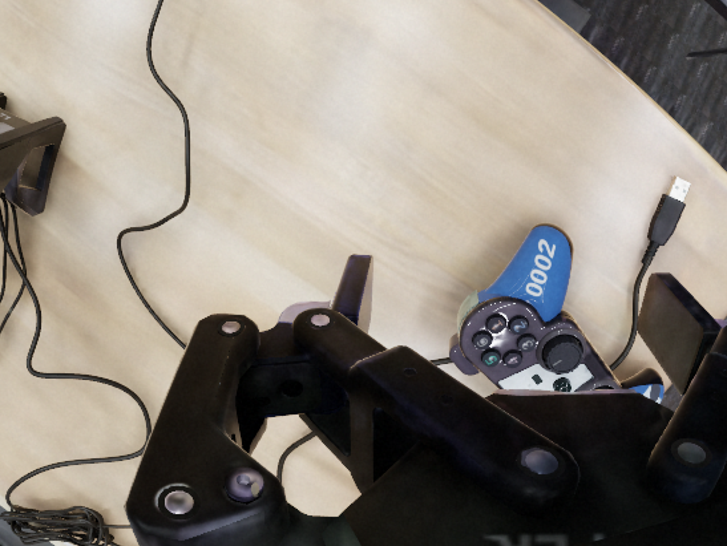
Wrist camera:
From where the camera stands, is the tangled speaker cable at pixel 92,517 or the usb plug at pixel 662,223 closer?
The usb plug

Tell which is farther away: the spot at pixel 263,114 or the spot at pixel 677,91.
The spot at pixel 677,91

Is the spot at pixel 627,199 or is the spot at pixel 128,480 the farther one from the camera?
The spot at pixel 128,480

Which one is more in the foreground, the spot at pixel 719,157 or the spot at pixel 520,202?
The spot at pixel 520,202

In this picture, how far from the camera is the spot at pixel 24,97 in cm?
29.2 centimeters

how far between the tangled speaker cable at pixel 92,517 and the usb plug at pixel 662,223
I need it in cm.
48.2 centimeters

